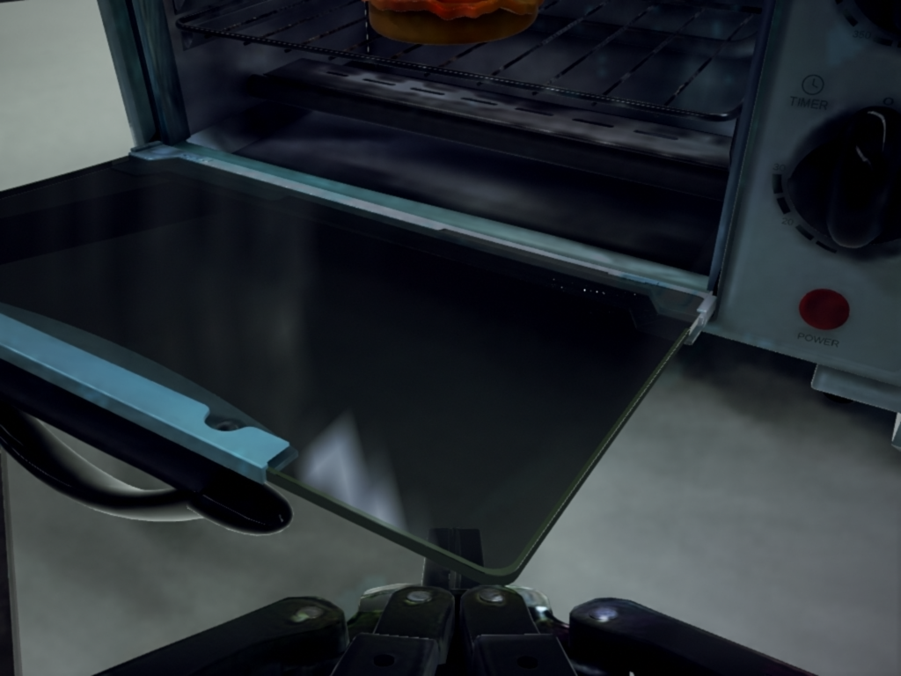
left or right from the jaws to point 48,532	left
shift to point the gripper at point 795,197 (centimetres)	right: 9.3 and up: 8.6
tool-frame move to point 854,217 (centimetres)	right: 9.9, up: 8.0 and forward: 2.5
tool tip to point 795,197 along axis (centimetres)	4.6
